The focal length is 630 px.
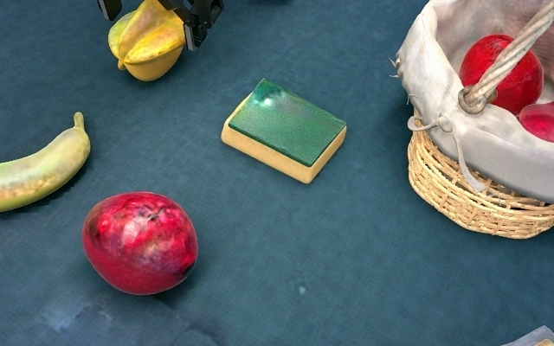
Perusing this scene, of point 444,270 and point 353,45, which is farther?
point 353,45

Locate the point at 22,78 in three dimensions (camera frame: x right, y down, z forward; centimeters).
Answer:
(-25.1, -9.3, 62.0)

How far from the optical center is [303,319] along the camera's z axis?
48.4 cm

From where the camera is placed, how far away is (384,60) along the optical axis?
0.691 meters

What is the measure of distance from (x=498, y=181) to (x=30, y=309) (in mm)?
371

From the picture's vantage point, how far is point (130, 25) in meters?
0.584

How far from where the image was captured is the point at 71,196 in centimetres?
53.6

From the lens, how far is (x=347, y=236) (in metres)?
0.537

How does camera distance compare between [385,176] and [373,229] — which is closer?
[373,229]

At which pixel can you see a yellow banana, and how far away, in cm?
(18, 176), 50.1 cm

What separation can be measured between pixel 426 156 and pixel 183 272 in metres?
0.234

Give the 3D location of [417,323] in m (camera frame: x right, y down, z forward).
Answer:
(0.110, 0.117, 0.491)

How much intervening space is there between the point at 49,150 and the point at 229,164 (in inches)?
6.10

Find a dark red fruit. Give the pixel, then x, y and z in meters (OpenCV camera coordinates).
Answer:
(155, 232), at (-0.084, 0.041, 0.437)

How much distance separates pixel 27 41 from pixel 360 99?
1.149 feet

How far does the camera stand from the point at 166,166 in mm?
567

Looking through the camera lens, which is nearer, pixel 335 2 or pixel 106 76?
pixel 106 76

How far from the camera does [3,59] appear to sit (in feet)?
2.083

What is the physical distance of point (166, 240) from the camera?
17.27 inches
